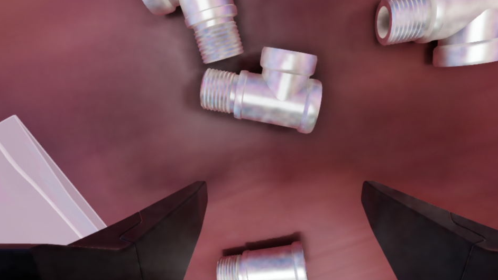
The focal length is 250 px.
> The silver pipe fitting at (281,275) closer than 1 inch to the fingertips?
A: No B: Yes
A
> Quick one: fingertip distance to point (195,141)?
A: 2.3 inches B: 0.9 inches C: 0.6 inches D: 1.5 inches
A
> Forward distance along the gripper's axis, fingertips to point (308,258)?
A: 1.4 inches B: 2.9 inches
A
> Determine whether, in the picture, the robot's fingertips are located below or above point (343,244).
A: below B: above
B
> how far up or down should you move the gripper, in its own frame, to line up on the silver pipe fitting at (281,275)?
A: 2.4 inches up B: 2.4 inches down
B
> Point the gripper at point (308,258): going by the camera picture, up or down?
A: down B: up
A
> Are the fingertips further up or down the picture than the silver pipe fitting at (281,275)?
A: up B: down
A
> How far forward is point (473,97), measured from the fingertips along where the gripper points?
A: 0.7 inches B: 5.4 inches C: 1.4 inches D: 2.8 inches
C
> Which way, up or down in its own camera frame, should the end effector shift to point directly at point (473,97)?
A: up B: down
A
